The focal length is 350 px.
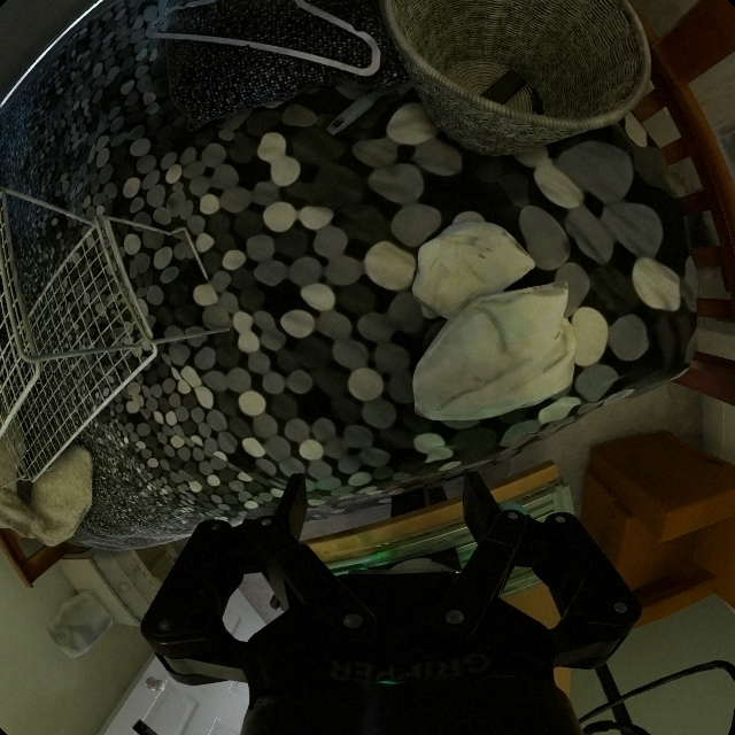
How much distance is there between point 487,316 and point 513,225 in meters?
0.169

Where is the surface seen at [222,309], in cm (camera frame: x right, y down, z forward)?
(-25.0, -10.0, 56.9)

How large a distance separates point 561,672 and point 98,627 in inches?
65.91

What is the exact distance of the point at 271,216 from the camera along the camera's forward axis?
0.524 metres

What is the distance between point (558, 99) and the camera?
36.5 centimetres

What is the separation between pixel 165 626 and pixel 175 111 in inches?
30.40

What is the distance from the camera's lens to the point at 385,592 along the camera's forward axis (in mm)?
89

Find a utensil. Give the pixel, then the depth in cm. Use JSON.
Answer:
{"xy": [356, 107], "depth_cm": 45.5}

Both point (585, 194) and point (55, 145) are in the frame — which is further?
point (55, 145)

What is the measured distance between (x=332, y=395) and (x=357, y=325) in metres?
0.117

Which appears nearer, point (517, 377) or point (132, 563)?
point (517, 377)

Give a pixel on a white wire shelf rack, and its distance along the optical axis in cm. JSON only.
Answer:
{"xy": [106, 253], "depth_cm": 38.0}

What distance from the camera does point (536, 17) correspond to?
10.66 inches

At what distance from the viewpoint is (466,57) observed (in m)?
0.407

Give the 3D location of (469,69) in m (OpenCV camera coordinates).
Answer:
(0.166, -0.486, 0.418)

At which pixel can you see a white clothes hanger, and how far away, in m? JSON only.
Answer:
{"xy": [301, 54], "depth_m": 0.358}

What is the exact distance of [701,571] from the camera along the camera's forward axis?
0.789m

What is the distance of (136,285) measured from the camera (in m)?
0.564

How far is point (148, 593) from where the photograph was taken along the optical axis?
41.98 inches

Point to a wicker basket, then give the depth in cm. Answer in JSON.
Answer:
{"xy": [448, 100], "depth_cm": 26.8}

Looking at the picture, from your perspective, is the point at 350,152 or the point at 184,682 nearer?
the point at 184,682
